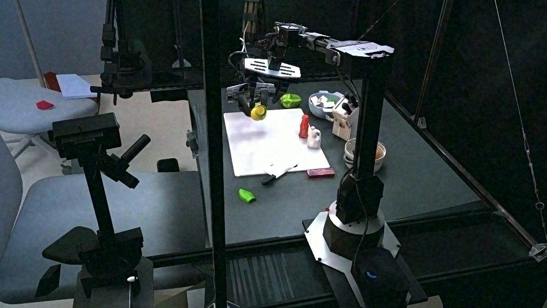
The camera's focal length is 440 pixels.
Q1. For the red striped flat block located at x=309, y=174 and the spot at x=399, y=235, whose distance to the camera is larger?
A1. the red striped flat block located at x=309, y=174

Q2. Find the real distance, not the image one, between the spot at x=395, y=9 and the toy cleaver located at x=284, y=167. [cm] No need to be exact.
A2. 75 centimetres

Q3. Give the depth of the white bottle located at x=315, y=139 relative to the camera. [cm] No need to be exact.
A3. 132 centimetres

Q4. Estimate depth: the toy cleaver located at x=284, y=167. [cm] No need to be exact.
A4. 125 centimetres

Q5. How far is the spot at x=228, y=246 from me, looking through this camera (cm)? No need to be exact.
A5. 98 centimetres

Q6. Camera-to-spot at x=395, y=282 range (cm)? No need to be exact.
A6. 85 centimetres

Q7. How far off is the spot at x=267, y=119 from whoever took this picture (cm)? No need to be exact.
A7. 148 centimetres

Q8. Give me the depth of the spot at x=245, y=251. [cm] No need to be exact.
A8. 99 centimetres

